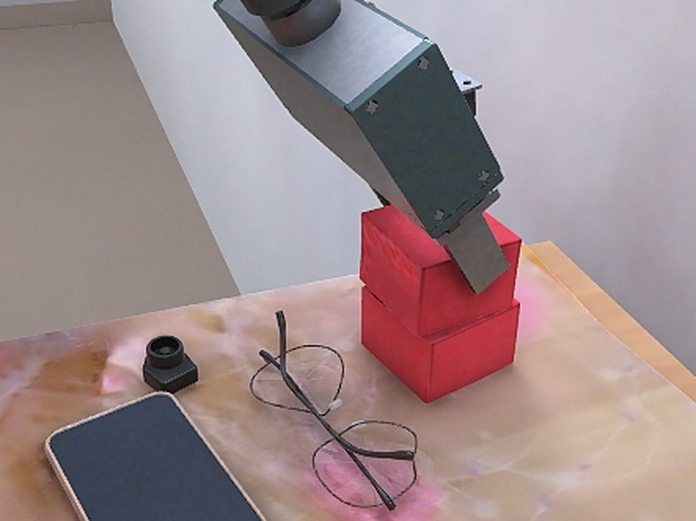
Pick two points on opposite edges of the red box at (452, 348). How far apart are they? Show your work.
Actual size: about 9.4 cm
Endpoints: (361, 341), (515, 354)
Size in pixels = sqrt((515 - 361)^2 + (354 - 341)^2) = 155 px
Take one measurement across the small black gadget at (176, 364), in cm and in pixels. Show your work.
Actual size: about 2.9 cm
Endpoints: (143, 364), (194, 364)
Size in pixels = 194 - 143 = 51 px
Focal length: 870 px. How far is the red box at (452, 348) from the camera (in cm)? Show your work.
Depth = focal length * actual size / size in pixels = 870 * 9.4 / 155 = 52.8 cm
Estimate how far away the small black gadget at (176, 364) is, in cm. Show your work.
Depth = focal length * actual size / size in pixels = 870 * 2.9 / 51 = 49.5 cm
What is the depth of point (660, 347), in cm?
55.2
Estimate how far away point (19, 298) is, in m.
1.83
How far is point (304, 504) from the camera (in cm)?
43.2
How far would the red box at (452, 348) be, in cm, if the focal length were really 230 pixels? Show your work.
Depth = focal length * actual size / size in pixels = 230 * 9.4 / 155 = 13.9 cm
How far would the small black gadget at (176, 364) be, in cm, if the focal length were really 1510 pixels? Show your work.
Depth = focal length * actual size / size in pixels = 1510 * 2.9 / 51 = 85.9 cm
